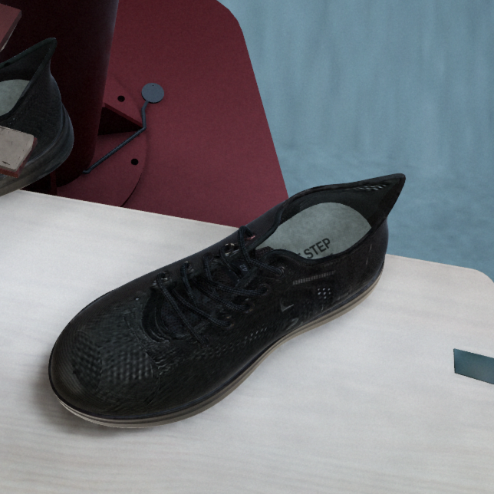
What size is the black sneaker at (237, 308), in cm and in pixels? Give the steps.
True size ~ 26.0 cm
Opposite edges: (60, 401), (388, 229)
Size in pixels = sqrt((388 - 60)**2 + (401 - 229)**2) = 370 px
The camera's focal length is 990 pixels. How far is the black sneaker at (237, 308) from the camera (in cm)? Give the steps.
Distance from the camera = focal length * true size / size in pixels = 990 * 26.0 / 370 = 69.6 cm
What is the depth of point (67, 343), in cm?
67.3
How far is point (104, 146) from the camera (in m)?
1.170
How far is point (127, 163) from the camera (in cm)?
116.3
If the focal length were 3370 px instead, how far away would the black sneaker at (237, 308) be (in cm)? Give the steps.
Distance from the camera = focal length * true size / size in pixels = 3370 * 26.0 / 370 = 236.8 cm
